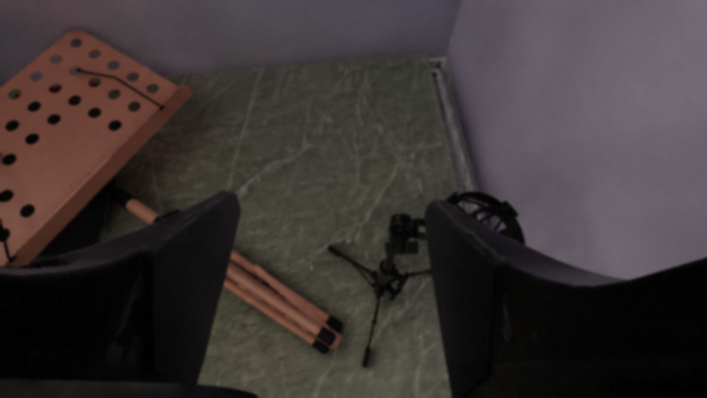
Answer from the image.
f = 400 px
| measured depth of pixel (588, 25) | 41.8 centimetres |
| the black microphone stand located at (399, 243) distance from pixel (223, 71) | 62.8 centimetres |
| pixel (0, 83)/the black microphone stand located at (399, 243) closer to camera | The black microphone stand located at (399, 243) |
